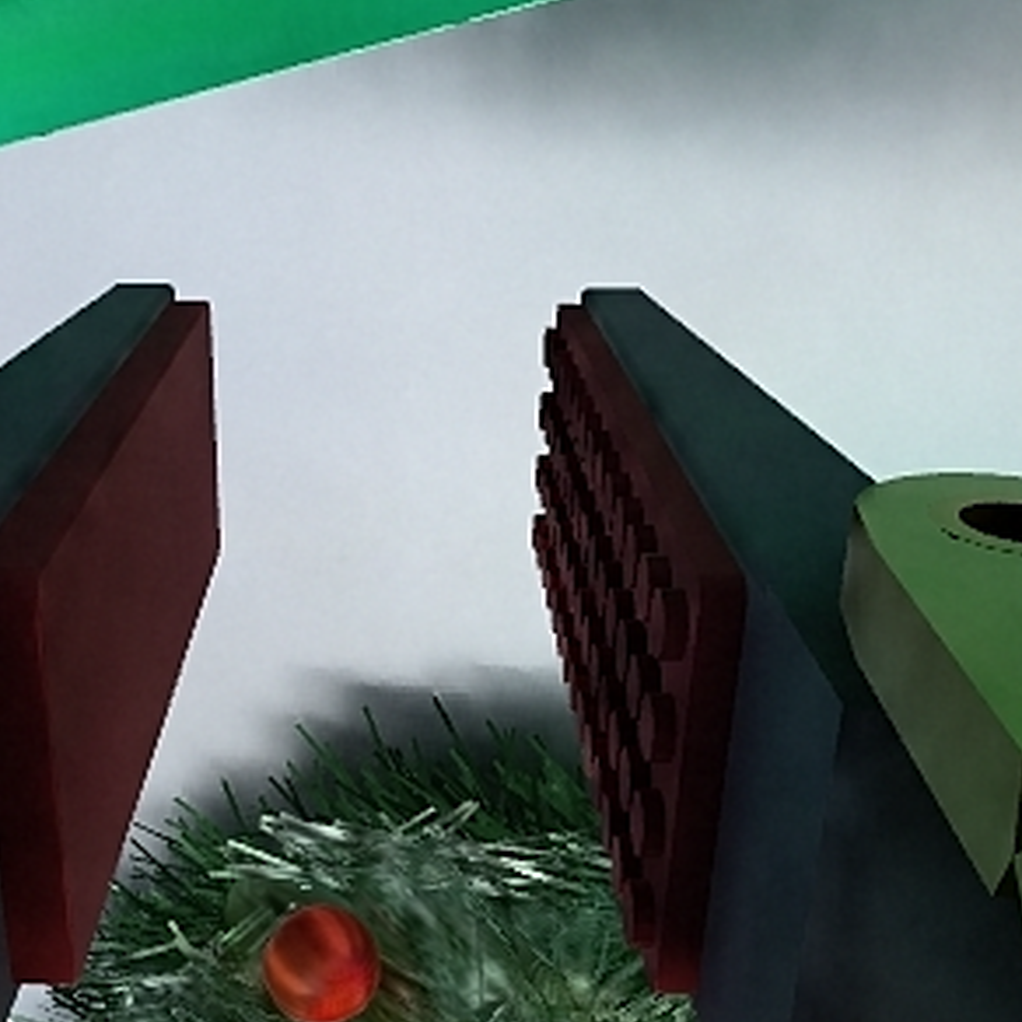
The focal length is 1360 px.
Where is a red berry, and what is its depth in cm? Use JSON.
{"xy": [316, 957], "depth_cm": 26.3}
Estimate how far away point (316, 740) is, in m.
0.326
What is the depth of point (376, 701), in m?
0.317
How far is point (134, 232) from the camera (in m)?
0.268
